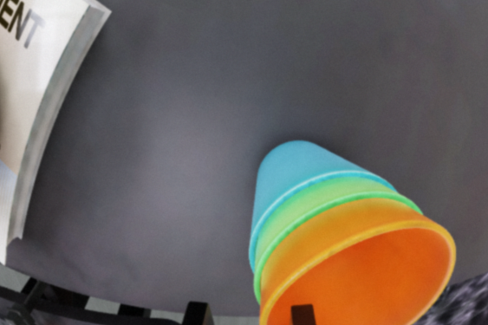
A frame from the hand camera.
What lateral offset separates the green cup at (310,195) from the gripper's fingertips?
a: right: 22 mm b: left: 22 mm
a
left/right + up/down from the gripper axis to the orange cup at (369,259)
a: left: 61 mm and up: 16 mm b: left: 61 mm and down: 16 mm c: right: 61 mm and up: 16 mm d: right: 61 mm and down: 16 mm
d
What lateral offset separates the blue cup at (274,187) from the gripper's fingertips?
right: 9 mm
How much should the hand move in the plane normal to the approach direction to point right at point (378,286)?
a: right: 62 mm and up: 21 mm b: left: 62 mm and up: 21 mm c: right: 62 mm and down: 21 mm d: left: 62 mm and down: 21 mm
c
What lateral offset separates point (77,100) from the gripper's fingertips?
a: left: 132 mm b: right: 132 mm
a
